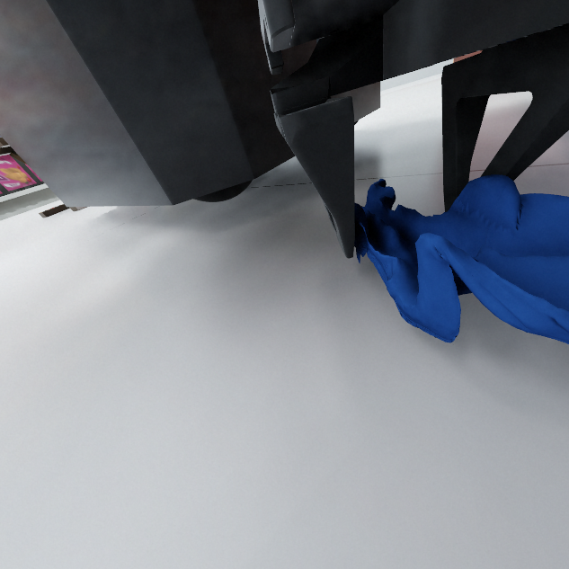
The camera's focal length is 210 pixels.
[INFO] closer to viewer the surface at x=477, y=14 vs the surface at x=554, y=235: The surface at x=477, y=14.
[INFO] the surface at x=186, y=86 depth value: 152 mm.
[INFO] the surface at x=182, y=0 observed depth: 123 mm.
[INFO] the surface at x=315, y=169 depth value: 63 mm.
